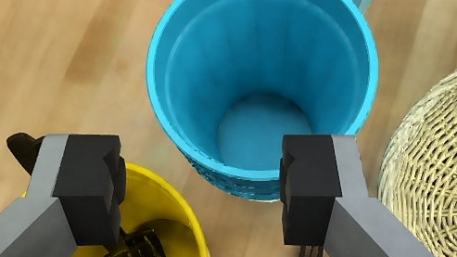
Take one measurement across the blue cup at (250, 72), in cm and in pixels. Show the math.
Actual size ≈ 7.5 cm
Opposite edges: (160, 124), (359, 10)
Size in the image = √((359 − 160)² + (124 − 10)²) = 229 px
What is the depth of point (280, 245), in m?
0.325
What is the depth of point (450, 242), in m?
0.313
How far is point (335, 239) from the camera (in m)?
0.106
